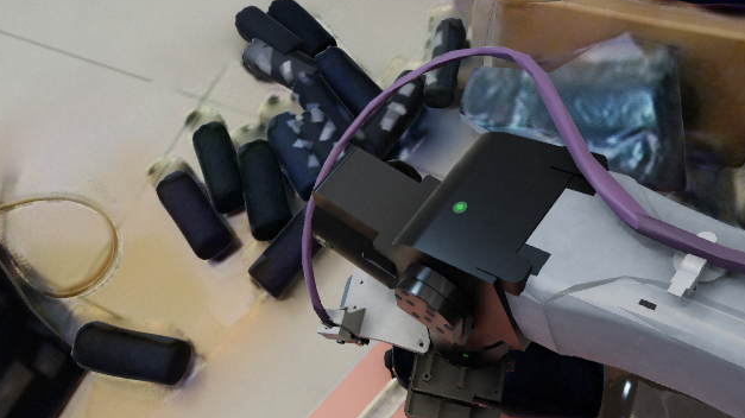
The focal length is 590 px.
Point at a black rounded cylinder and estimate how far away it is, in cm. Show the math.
Position in the image: (139, 348)
Opposite edges: (73, 341), (187, 366)
Size in the image = √((187 − 73)² + (366 − 341)²) = 117 px
True size ≈ 16.6 cm
Depth = focal length × true size / size in the image = 590 × 16.6 / 117 = 83.7 cm
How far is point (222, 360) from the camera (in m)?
0.848
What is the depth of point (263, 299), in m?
0.875
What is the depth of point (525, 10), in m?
0.738
